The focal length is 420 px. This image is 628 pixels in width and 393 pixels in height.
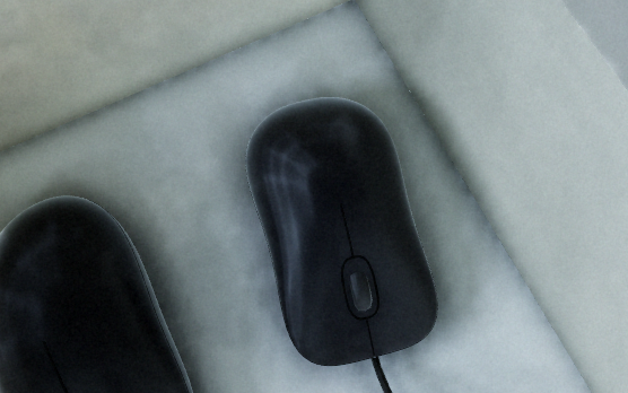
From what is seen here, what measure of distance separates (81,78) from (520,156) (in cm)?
16.5

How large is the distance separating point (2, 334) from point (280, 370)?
9.5cm

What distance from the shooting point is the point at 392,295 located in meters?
0.149

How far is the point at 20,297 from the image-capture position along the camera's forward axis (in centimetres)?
13.1

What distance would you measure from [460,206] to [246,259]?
0.092 m

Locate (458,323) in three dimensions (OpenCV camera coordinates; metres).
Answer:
(0.057, 0.050, 0.170)

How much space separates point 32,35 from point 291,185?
9.9 centimetres

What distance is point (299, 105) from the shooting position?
16.9 centimetres

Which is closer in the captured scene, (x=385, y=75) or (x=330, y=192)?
(x=330, y=192)

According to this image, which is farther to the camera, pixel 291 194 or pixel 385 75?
pixel 385 75

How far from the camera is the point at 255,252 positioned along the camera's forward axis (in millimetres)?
174

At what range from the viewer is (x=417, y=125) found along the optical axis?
189mm

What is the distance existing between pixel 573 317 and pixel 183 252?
0.488ft

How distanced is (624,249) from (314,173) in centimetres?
9.1

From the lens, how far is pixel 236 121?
187 mm

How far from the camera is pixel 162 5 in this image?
15.0cm

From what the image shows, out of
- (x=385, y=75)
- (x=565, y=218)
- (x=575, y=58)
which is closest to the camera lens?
(x=575, y=58)

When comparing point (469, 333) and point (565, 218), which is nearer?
point (565, 218)

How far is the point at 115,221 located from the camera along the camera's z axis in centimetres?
16.1

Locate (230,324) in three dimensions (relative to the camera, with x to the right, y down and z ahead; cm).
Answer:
(-3.3, 5.1, 16.7)

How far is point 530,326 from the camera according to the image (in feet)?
0.559

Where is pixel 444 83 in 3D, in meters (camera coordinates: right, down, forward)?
(0.050, -0.043, 0.164)

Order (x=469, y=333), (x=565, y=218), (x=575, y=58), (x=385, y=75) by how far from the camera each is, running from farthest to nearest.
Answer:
(x=385, y=75), (x=469, y=333), (x=565, y=218), (x=575, y=58)
